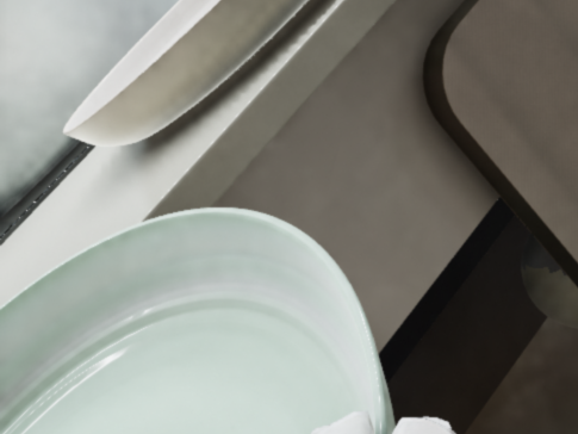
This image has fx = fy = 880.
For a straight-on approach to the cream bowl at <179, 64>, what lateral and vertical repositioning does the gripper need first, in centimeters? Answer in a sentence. In the plane at right angles to the fingers, the tool must move to align with the cream bowl at <179, 64> by 7.7 centimetres left and 3.3 centimetres up.
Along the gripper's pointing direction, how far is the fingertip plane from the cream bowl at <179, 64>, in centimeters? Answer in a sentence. Looking down the gripper's axis, the fingertips are behind the cream bowl at <179, 64> by 22.0 centimetres.
